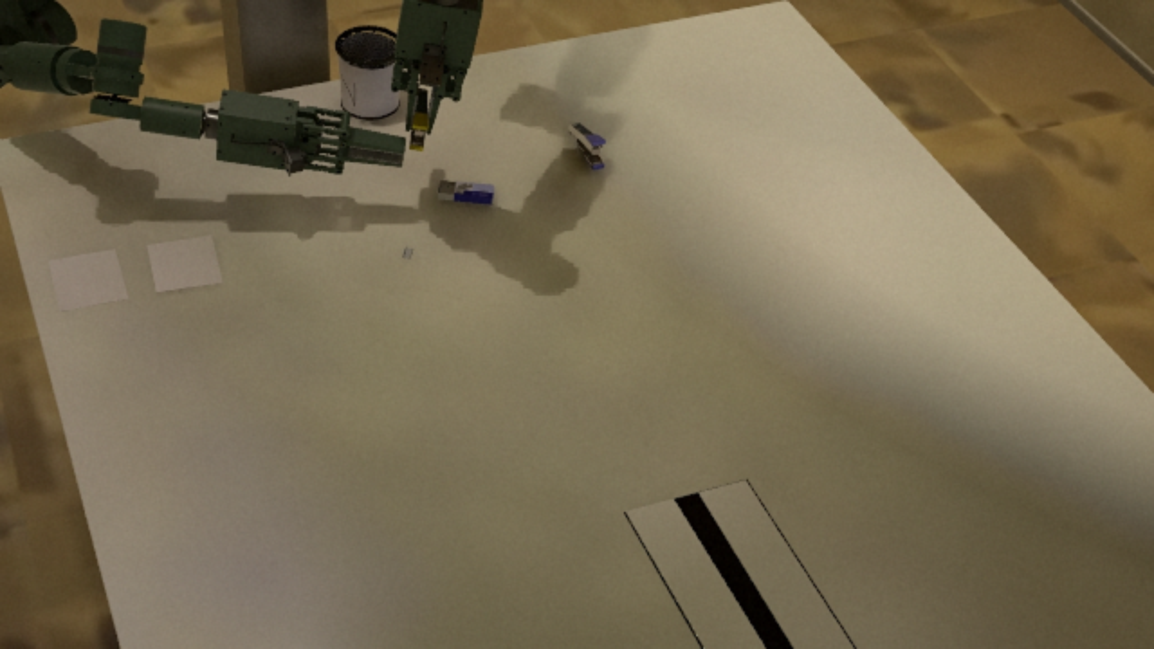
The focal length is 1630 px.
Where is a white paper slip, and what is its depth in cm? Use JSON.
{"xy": [73, 280], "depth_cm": 196.9}
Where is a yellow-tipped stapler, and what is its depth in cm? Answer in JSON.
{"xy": [421, 128], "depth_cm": 203.5}
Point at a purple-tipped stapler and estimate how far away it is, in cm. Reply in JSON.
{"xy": [588, 146], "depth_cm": 219.2}
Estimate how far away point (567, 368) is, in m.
1.910
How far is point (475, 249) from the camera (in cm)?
205.9
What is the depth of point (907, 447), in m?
1.849
